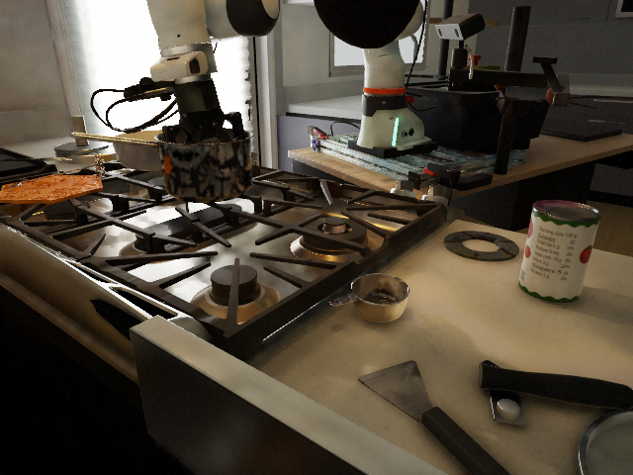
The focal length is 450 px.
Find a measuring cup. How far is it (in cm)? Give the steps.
Location: (394, 292)
Edges: (351, 286), (405, 307)
Size in pixels = sqrt((405 - 351)**2 + (307 - 286)**2) = 58 px
True size ~ 6.8 cm
Depth = focal length * true size / size in pixels = 450 * 6.8 / 58 = 52.8 cm
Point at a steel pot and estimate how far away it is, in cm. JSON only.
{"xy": [186, 180], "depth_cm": 76.2}
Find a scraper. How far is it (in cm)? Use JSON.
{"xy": [396, 389], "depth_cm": 41.8}
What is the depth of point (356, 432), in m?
0.242
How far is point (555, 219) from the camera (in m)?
0.529
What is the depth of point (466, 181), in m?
1.085
